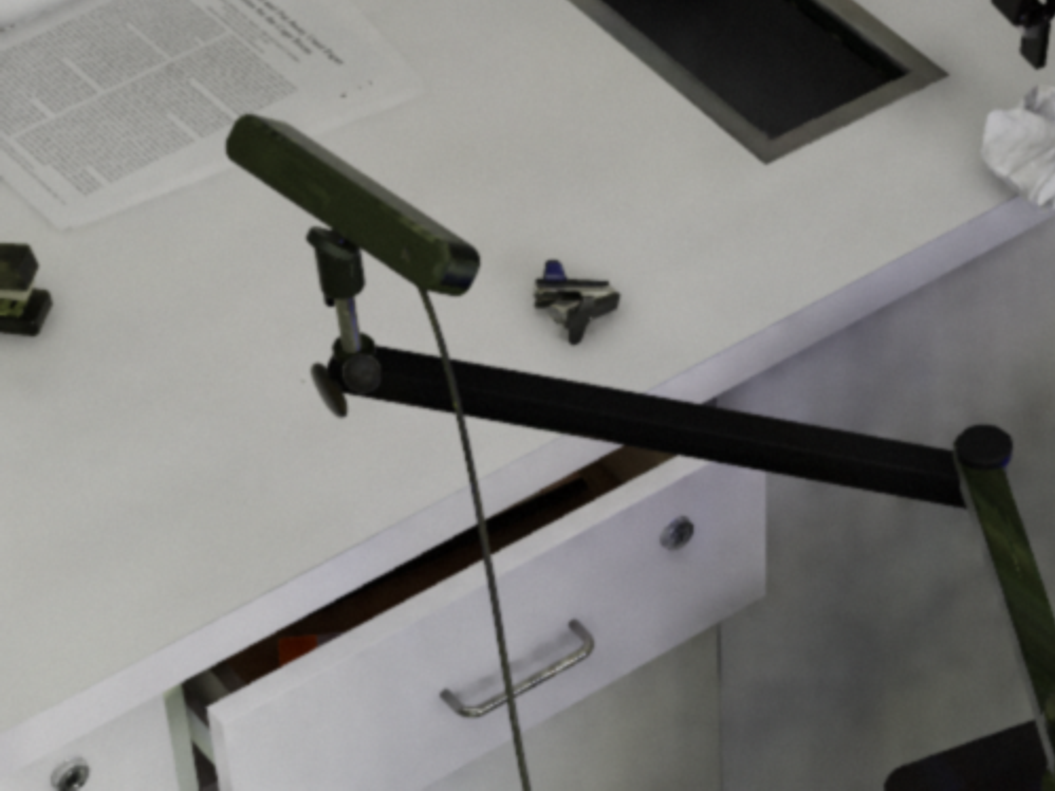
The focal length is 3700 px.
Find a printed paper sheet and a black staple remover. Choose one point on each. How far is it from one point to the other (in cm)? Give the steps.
Printed paper sheet: at (110, 115), depth ~ 261.3 cm
Black staple remover: at (593, 297), depth ~ 242.5 cm
Offset in the image plane ~ 37.5 cm
Depth offset = 261.3 - 242.5 = 18.8 cm
Distance = sqrt(offset in the image plane**2 + depth offset**2) = sqrt(37.5**2 + 18.8**2) = 41.9 cm
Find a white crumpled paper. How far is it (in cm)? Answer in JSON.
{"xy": [1043, 140], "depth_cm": 254.1}
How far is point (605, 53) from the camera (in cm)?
267.2
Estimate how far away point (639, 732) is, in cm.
266.3
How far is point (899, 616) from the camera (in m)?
2.801
